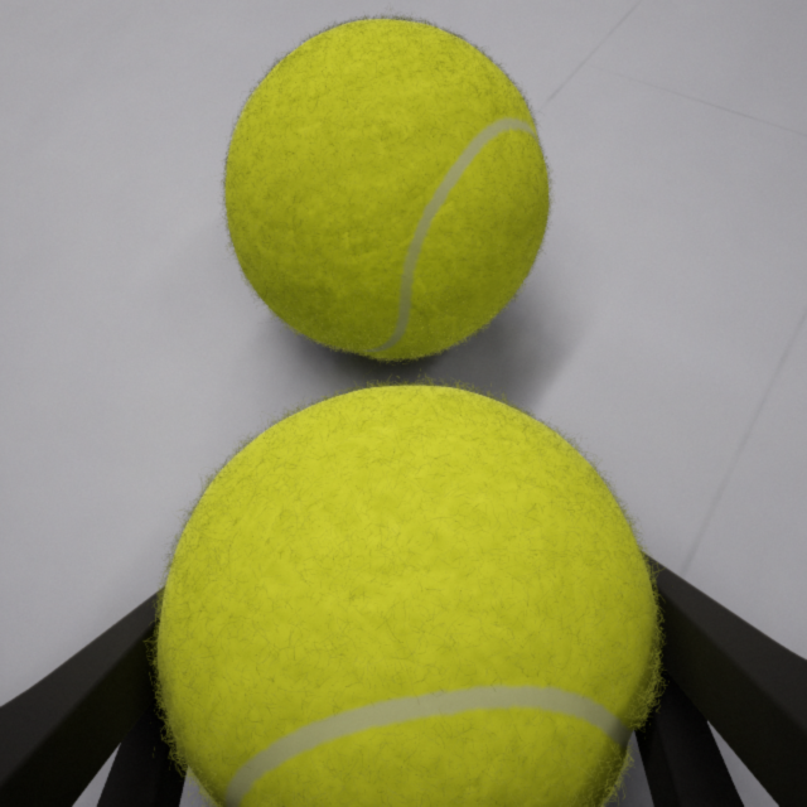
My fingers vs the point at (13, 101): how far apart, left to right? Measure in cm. 12.6 centimetres left
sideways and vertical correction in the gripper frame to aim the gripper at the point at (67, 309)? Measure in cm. 8.5 centimetres left; 1.4 centimetres up
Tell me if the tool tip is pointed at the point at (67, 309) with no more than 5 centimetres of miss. no
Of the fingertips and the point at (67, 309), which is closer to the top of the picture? the point at (67, 309)
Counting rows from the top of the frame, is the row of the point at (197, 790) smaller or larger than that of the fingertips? larger
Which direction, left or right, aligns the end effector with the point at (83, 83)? left
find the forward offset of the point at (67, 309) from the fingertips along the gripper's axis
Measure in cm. 8.4 centimetres
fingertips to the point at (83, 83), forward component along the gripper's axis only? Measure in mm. 171 millimetres
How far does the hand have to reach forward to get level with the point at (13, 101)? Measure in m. 0.163 metres
